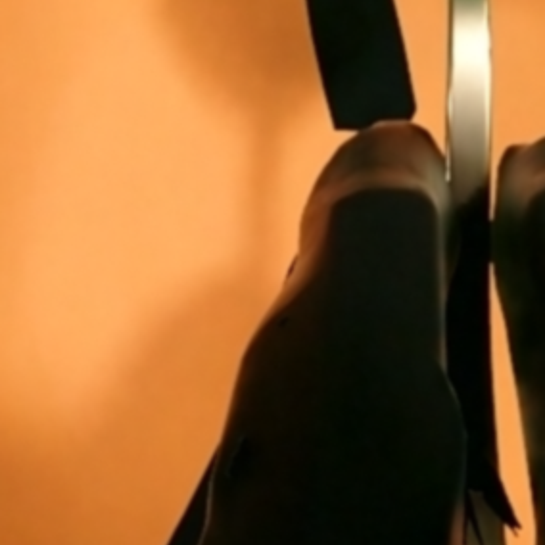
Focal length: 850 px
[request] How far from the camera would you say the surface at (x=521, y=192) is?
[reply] about 79 mm
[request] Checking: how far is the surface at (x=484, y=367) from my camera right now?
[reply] about 99 mm
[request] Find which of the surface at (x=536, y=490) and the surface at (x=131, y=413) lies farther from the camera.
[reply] the surface at (x=131, y=413)
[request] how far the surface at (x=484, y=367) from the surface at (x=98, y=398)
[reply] about 96 mm
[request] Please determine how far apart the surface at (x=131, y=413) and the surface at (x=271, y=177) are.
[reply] about 53 mm
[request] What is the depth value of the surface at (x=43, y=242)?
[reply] about 177 mm
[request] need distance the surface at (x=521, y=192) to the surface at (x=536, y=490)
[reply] about 28 mm
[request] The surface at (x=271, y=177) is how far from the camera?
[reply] about 170 mm
